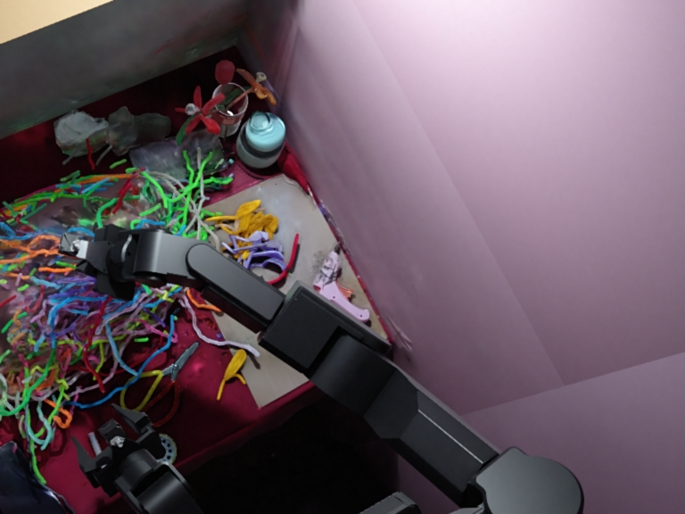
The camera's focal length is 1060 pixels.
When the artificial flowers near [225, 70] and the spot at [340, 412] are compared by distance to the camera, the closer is the artificial flowers near [225, 70].
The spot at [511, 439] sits 1.6 m from the camera.
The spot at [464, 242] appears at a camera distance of 1.5 m.
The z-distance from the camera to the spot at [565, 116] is 1.1 m.
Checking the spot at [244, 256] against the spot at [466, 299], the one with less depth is the spot at [466, 299].
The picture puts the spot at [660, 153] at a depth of 1.0 m.
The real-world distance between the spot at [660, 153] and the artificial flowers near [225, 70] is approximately 0.9 m.
